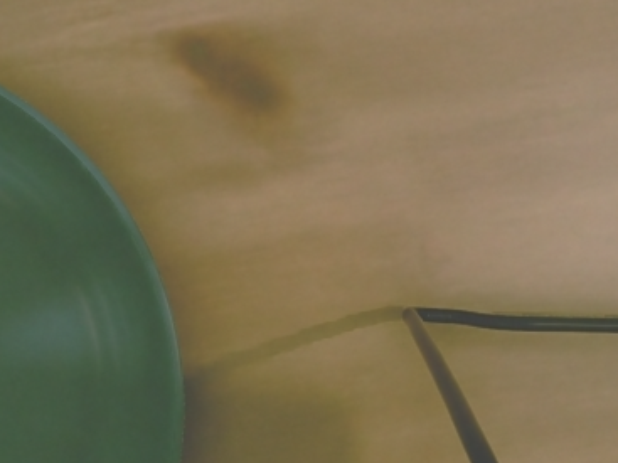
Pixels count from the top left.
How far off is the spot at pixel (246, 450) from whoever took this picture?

Around 0.261 m.

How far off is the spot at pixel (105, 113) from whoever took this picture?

Around 0.260 m.

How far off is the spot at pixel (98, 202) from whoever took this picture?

Around 0.242 m.

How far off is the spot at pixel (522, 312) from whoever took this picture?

Around 0.263 m.

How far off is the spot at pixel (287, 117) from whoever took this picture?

Around 0.261 m.

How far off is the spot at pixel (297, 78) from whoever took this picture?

Around 0.261 m.

